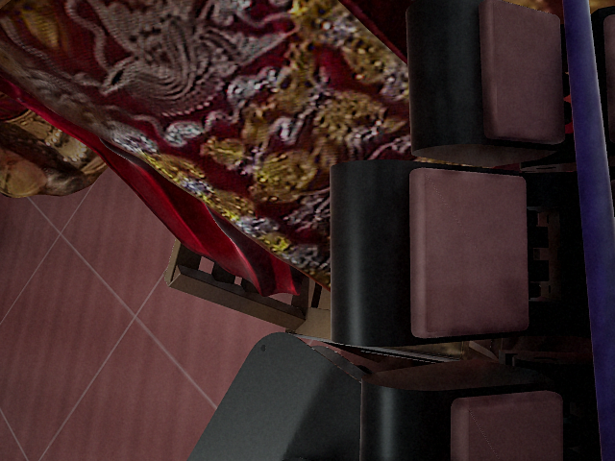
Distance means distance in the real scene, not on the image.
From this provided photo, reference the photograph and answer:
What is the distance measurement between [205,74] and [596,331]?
1.000 ft

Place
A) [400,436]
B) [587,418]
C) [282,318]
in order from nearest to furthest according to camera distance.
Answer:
[400,436] → [587,418] → [282,318]

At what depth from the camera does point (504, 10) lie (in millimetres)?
100

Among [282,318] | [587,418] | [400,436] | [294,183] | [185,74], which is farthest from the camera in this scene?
[282,318]

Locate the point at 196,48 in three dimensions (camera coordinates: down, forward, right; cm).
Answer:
(-10.4, 33.5, -6.3)

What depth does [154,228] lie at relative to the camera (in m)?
2.006

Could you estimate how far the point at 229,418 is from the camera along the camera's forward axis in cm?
112.0

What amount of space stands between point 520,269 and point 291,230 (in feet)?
1.246

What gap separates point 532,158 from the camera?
0.118 metres

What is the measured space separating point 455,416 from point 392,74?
367mm

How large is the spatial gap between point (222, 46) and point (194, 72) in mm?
22

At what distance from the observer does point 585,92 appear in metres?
0.099

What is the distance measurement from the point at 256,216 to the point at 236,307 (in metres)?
0.593

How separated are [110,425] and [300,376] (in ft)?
3.282

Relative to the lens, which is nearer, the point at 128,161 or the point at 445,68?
the point at 445,68

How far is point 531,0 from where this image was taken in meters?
0.425

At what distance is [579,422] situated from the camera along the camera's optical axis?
0.094m

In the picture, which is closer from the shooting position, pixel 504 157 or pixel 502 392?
pixel 502 392

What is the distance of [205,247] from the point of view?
0.526 metres

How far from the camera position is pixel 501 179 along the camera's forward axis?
3.44 inches

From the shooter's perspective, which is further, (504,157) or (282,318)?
(282,318)

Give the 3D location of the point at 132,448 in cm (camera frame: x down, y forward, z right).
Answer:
(63.9, 173.1, -51.5)

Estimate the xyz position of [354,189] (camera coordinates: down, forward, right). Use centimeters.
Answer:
(-0.6, 8.3, 0.7)
